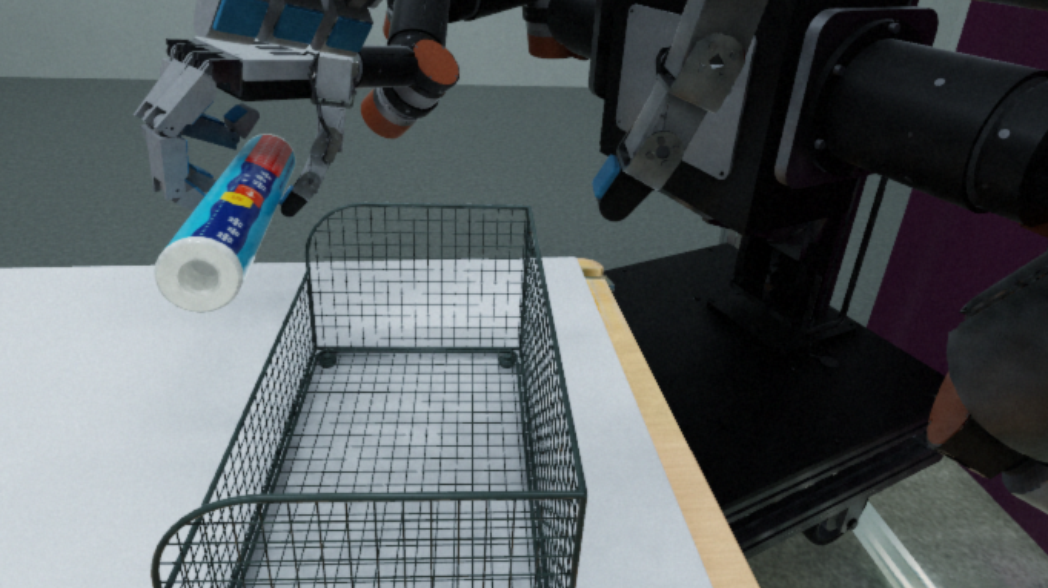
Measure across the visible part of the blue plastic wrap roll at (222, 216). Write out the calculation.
Real span ≈ 6.0 cm
Edge pixels: (201, 201), (259, 245)
Span in the image = √((259 − 201)² + (245 − 201)²) = 73 px
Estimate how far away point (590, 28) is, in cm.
101.5
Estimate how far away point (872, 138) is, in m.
0.629
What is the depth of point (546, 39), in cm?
119.0
